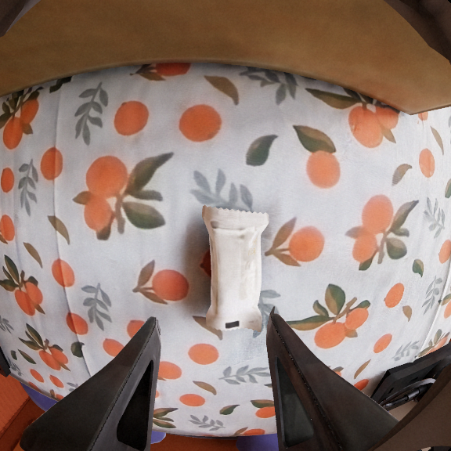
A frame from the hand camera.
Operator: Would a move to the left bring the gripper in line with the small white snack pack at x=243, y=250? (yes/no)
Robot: No
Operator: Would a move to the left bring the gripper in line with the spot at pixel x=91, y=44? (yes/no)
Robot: Yes
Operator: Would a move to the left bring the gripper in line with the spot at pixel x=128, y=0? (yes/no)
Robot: Yes
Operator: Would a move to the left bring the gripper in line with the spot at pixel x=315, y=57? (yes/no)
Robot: No
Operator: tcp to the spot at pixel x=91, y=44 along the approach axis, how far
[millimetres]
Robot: 37 mm
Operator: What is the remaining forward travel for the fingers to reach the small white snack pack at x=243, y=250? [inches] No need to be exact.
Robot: 1 in
